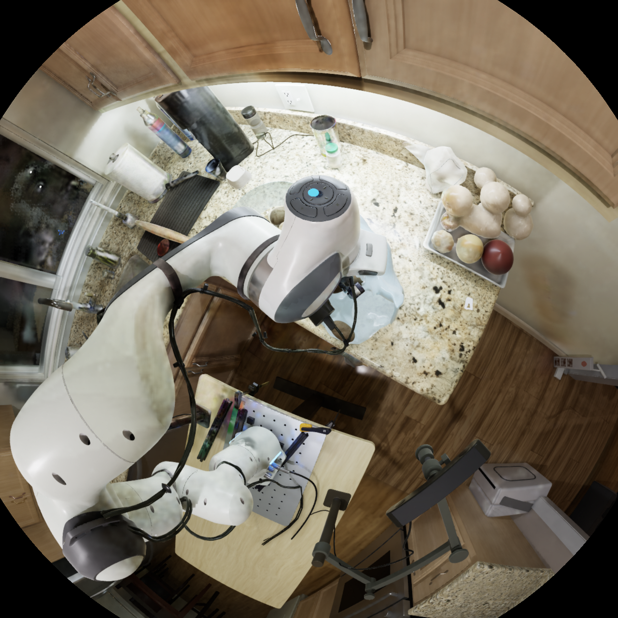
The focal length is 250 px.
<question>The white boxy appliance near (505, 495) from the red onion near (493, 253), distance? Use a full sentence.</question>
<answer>As the crow flies, the white boxy appliance near (505, 495) to the red onion near (493, 253) is 55.3 inches.</answer>
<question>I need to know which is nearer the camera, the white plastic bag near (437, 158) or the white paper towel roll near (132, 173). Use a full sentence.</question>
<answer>Comparing how far the white plastic bag near (437, 158) and the white paper towel roll near (132, 173) are from the camera, the nearer is the white plastic bag.</answer>
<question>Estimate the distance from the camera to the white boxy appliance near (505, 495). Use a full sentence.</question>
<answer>The estimated depth of the white boxy appliance near (505, 495) from the camera is 32.3 inches.</answer>
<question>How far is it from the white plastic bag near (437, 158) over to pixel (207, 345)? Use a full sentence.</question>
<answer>The distance of the white plastic bag near (437, 158) from pixel (207, 345) is about 48.2 inches.</answer>
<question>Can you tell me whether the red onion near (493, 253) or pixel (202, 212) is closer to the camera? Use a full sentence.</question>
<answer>Of pixel (202, 212) and the red onion near (493, 253), the one nearer the lens is the red onion near (493, 253).</answer>
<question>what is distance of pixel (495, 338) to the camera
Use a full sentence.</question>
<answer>Relative to the camera, pixel (495, 338) sits at a depth of 52.0 inches.</answer>
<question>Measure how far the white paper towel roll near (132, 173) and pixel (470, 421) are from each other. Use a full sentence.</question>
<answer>From the white paper towel roll near (132, 173) to pixel (470, 421) it is 89.8 inches.</answer>
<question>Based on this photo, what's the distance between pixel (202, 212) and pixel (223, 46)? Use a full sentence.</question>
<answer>In the real scene, pixel (202, 212) and pixel (223, 46) are separated by 28.2 inches, point to point.</answer>
